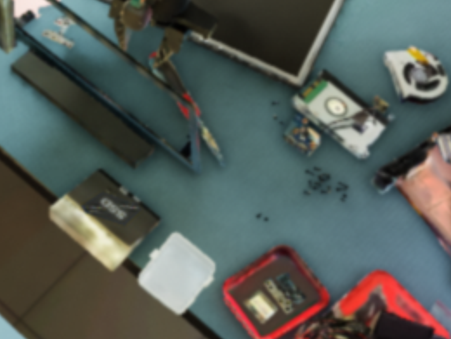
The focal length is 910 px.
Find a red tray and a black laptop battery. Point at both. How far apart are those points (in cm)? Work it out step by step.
Red tray: pixel (267, 263), depth ≈ 103.4 cm
Black laptop battery: pixel (130, 153), depth ≈ 107.8 cm
Gap across the image ≈ 19.9 cm
Depth gap = 107.8 - 103.4 = 4.4 cm
Total distance = √(gap across the image² + depth gap²) = √(19.9² + 4.4²) = 20.4 cm
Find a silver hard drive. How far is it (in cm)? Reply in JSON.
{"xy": [337, 101], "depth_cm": 113.6}
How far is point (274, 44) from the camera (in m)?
1.17
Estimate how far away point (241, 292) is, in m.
1.01
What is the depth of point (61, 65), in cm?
113.9
